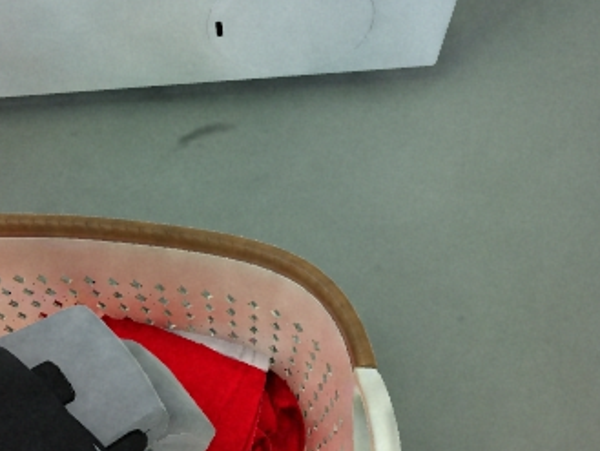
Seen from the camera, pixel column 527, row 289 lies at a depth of 19.5 in.
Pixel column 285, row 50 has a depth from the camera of 19.7 in.
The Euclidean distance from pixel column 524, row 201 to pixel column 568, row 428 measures 6.1 in.
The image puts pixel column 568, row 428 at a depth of 18.0 in.
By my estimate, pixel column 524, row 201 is 20.6 in from the camera.
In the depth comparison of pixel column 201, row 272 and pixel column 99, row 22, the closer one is pixel column 201, row 272.
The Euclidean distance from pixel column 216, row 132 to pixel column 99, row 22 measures 4.9 in.
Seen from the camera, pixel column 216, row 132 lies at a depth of 21.3 in.
